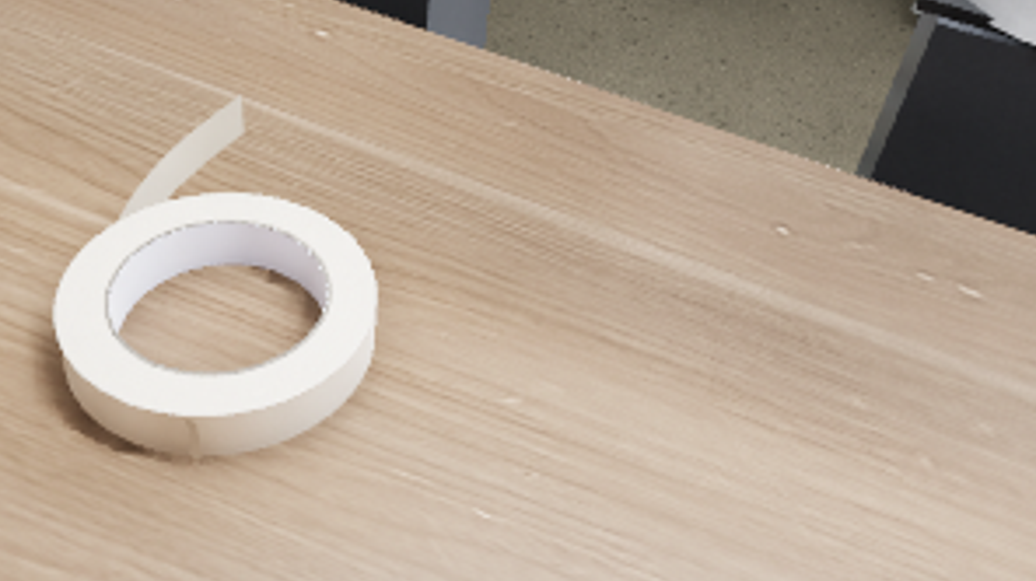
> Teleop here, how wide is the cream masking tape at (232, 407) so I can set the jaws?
0.113 m
